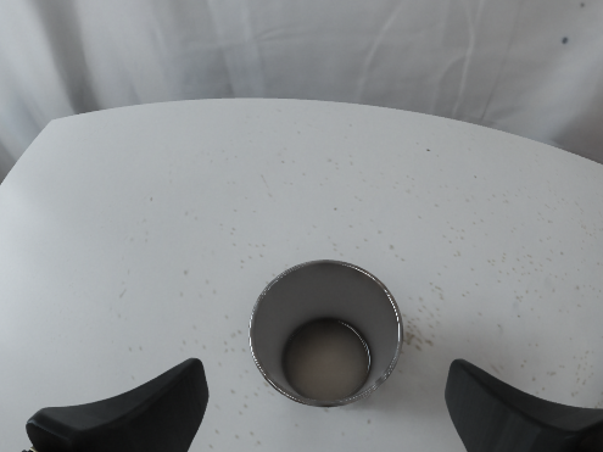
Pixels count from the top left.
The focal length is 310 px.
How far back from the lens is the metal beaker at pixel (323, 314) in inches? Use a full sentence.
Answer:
The metal beaker at pixel (323, 314) sits 8.1 inches from the camera.
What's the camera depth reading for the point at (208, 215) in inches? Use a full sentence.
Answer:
The distance from the camera to the point at (208, 215) is 10.8 inches.
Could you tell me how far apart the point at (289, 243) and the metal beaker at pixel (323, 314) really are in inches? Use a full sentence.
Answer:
A straight line from the point at (289, 243) to the metal beaker at pixel (323, 314) would be 2.8 inches long.
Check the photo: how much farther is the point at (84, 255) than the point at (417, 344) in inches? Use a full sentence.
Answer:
The difference in camera distance, the point at (84, 255) minus the point at (417, 344), is 2.7 inches.
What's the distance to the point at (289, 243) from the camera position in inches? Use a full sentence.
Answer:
Relative to the camera, the point at (289, 243) sits at a depth of 9.8 inches.
